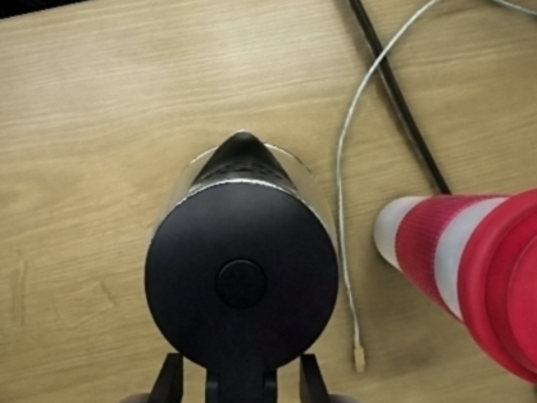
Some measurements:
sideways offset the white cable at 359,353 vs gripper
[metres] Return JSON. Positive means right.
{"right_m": 0.108}

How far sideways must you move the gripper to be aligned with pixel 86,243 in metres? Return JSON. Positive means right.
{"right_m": -0.153}

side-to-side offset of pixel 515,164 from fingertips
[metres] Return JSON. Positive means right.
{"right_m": 0.258}

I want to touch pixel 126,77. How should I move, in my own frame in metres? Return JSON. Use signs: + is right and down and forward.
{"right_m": -0.113, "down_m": -0.188, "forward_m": 0.157}

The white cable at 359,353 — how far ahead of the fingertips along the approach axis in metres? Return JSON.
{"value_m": 0.151}

